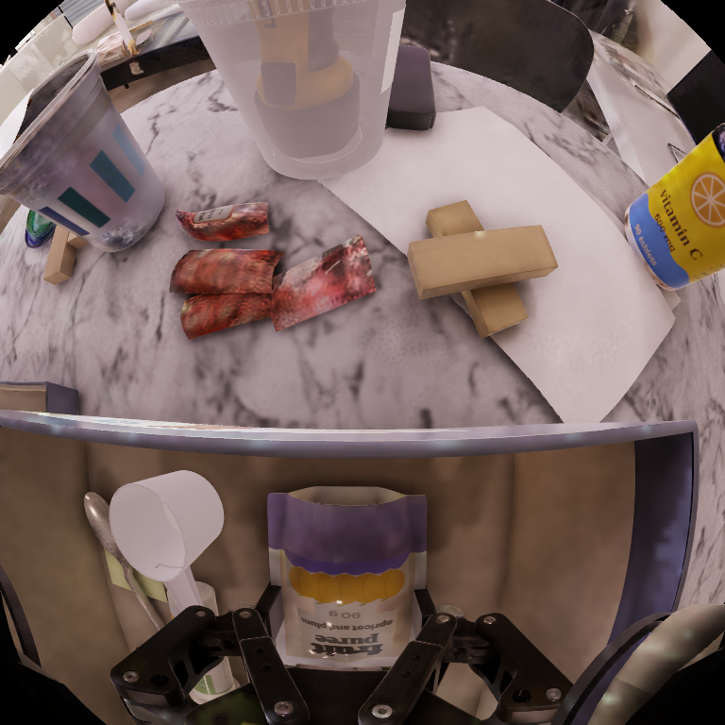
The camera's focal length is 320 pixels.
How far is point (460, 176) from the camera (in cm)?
17.9
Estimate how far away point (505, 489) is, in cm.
15.4
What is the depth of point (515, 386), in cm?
16.6
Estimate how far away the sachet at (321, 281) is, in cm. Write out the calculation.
Physical span ~ 5.8 cm
Endpoints: (272, 302), (370, 261)
Span in the image = sqrt((370 - 272)**2 + (302 - 261)**2) = 106 px
Depth = focal length * physical span / span in the image = 320 * 5.8 / 106 = 17.5 cm
